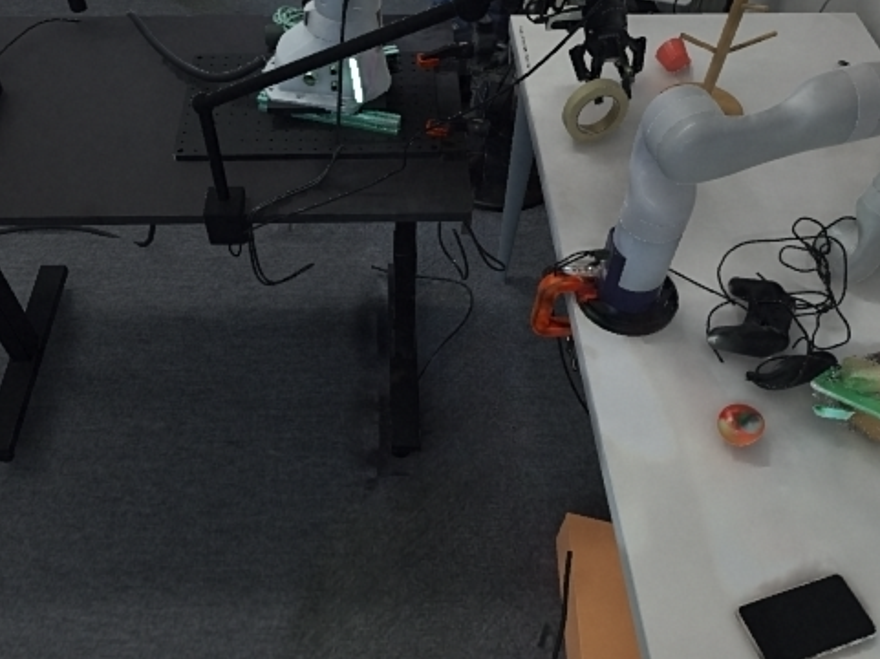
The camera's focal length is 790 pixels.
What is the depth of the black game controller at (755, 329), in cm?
110.2
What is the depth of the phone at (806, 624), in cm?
89.7
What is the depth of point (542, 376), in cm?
207.0
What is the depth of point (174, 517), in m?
1.829
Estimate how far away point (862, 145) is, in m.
1.469
